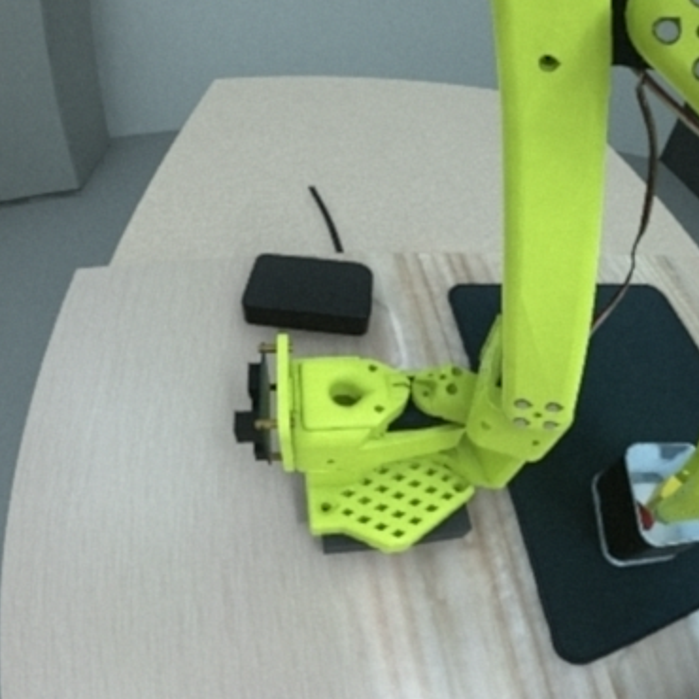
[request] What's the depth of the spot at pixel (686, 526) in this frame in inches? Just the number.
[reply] 8.5
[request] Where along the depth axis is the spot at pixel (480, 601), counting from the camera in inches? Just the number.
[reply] 8.3
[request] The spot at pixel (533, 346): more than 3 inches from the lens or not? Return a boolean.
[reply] True
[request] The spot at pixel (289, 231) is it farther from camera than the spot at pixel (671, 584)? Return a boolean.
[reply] True
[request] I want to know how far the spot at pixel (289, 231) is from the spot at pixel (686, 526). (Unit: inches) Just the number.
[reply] 17.3
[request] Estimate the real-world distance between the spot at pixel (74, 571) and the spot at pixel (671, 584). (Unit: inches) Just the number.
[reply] 13.9
